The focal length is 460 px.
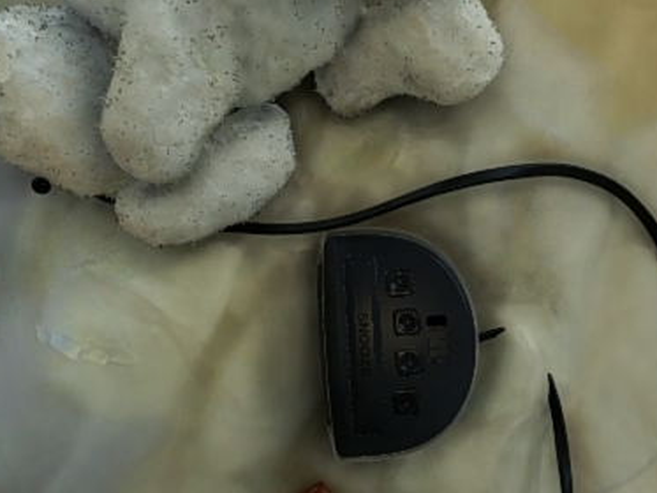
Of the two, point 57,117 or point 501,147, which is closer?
point 57,117

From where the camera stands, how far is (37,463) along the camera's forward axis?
0.18 meters

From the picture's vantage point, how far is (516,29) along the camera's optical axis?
0.673 feet

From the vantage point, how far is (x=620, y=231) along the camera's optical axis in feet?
0.68

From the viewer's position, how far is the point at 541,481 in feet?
0.67

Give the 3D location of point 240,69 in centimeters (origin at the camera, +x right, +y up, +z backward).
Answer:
(-3.0, 6.1, -17.2)

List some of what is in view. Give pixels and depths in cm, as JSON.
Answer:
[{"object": "black half-round gadget", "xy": [370, 386], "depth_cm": 17.4}, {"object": "teddy bear", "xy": [78, 115], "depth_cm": 16.5}]

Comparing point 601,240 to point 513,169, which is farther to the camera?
point 601,240

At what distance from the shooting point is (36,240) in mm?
217

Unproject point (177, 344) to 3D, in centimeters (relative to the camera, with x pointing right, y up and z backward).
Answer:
(-6.4, -4.3, -19.6)

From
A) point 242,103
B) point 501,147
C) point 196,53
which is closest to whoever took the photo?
point 196,53

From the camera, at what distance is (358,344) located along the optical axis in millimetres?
176

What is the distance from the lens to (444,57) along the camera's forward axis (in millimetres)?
173

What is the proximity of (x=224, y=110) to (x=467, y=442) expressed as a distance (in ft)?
0.56

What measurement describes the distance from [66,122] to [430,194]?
127mm

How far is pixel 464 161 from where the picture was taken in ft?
0.68

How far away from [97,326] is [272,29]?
13.7 centimetres

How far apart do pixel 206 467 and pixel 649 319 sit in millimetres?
214
